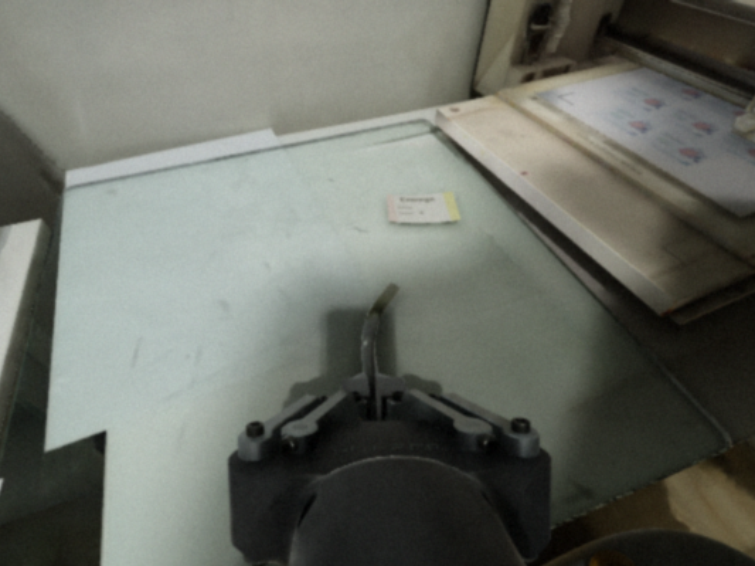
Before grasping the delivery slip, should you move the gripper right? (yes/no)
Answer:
yes
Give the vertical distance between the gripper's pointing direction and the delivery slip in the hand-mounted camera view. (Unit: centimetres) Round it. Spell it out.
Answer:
up by eleven centimetres
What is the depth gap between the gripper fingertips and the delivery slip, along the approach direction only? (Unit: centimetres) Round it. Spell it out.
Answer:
eleven centimetres
